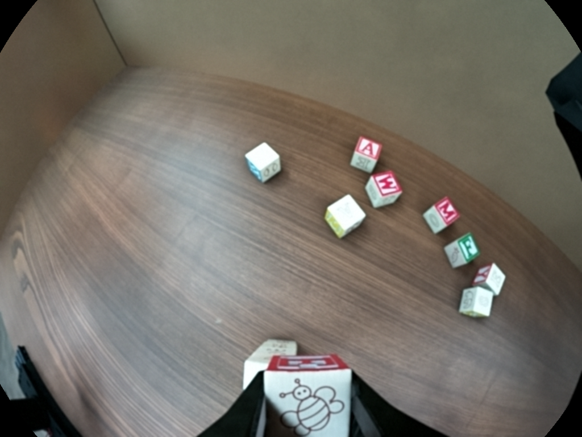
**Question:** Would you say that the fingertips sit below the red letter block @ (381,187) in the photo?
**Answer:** Yes.

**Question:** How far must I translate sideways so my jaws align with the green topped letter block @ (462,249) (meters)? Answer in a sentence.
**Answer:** To be in line with the green topped letter block @ (462,249), the fingertips should slide 0.199 metres to the right.

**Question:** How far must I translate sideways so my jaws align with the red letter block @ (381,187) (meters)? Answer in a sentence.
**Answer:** To be in line with the red letter block @ (381,187), the fingertips should slide 0.100 metres to the right.

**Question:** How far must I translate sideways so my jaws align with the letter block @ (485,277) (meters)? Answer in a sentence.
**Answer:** To be in line with the letter block @ (485,277), the fingertips should slide 0.236 metres to the right.

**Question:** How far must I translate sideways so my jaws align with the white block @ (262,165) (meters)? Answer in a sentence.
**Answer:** To be in line with the white block @ (262,165), the fingertips should slide 0.039 metres to the left.

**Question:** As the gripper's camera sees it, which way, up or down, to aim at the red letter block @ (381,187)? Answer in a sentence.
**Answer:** In the wrist camera image, pointing straight at the red letter block @ (381,187) requires the gripper to move up.

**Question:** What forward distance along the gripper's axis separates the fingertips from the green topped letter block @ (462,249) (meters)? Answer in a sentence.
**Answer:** Along where the gripper points, the separation between its tips and the green topped letter block @ (462,249) is 0.144 metres.

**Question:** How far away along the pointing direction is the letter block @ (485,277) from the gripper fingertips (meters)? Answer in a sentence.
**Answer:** Looking down the gripper's axis, the fingertips are behind the letter block @ (485,277) by 0.125 metres.

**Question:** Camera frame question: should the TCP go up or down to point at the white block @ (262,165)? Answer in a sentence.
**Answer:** Seen from the hand camera, aiming at the white block @ (262,165) calls for a shift up.

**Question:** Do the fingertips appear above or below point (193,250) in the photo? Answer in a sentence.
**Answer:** In the photo, the fingertips are below point (193,250).

